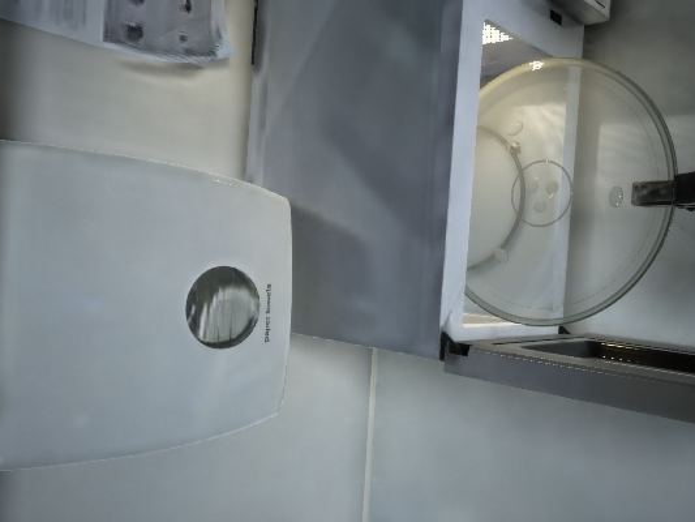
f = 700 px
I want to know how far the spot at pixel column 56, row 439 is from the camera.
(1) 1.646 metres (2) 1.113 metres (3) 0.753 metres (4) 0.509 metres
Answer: 4
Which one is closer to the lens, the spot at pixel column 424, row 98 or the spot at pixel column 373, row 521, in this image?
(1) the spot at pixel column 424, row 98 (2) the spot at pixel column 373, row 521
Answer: 1
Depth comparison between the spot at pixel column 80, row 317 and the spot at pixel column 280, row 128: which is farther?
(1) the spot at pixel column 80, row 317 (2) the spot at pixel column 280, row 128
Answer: 2
